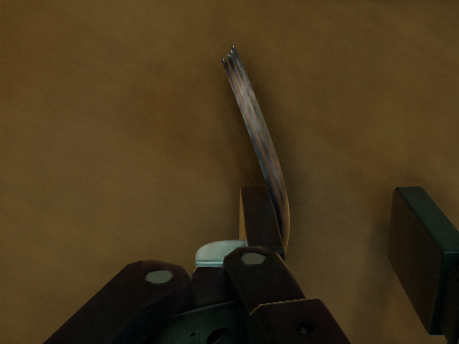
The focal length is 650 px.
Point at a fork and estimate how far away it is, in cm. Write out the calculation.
Location: (279, 197)
Opposite edges: (230, 50), (289, 231)
Apparent size = √((289 - 230)² + (231 - 50)²) = 190 px
Real size ≈ 4.8 cm
Distance = focal length · real size / apparent size = 650 · 4.8 / 190 = 16.4 cm
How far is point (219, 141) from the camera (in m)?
0.174
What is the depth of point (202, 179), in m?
0.179
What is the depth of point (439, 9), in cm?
16.1
